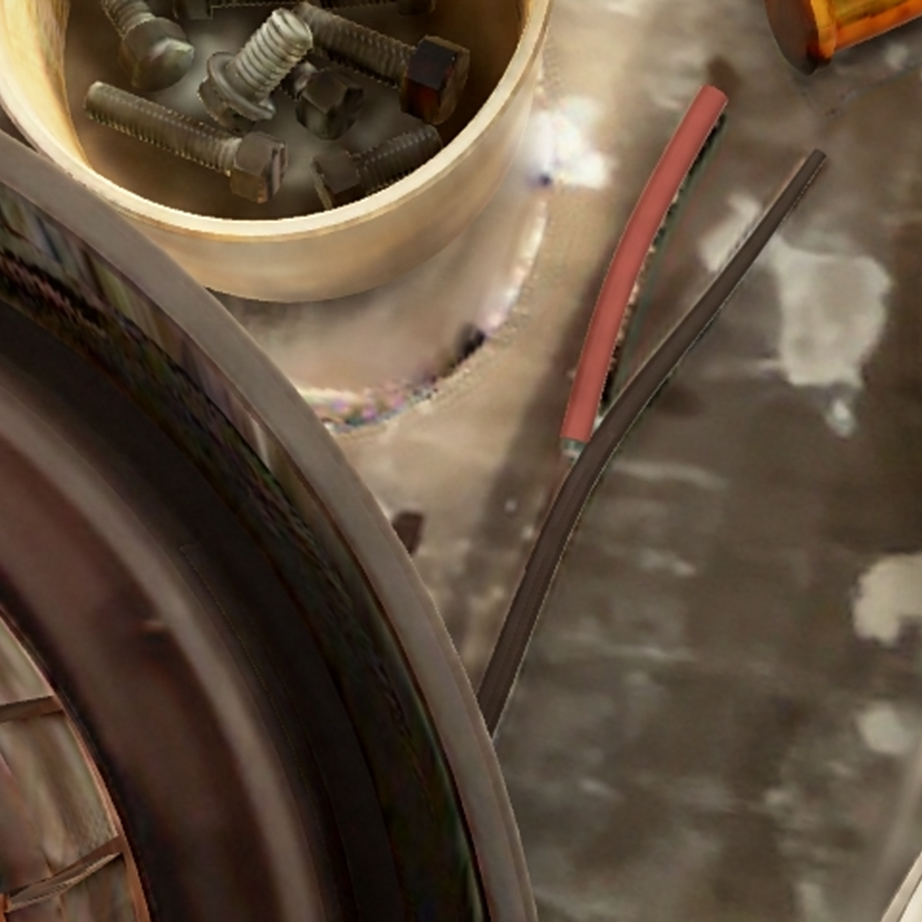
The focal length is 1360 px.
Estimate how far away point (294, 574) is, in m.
0.128
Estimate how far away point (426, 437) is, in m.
0.165
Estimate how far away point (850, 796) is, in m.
0.162
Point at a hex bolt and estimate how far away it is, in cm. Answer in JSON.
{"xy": [439, 92], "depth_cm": 15.4}
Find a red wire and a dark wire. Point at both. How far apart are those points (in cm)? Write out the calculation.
Red wire: pixel (708, 102), depth ≈ 16.2 cm
Dark wire: pixel (510, 654), depth ≈ 15.9 cm
Difference across the image ≈ 6.9 cm
Depth difference = 16.2 - 15.9 = 0.3 cm
Total distance = √(difference across the image² + depth difference²) = √(6.9² + 0.3²) = 6.9 cm
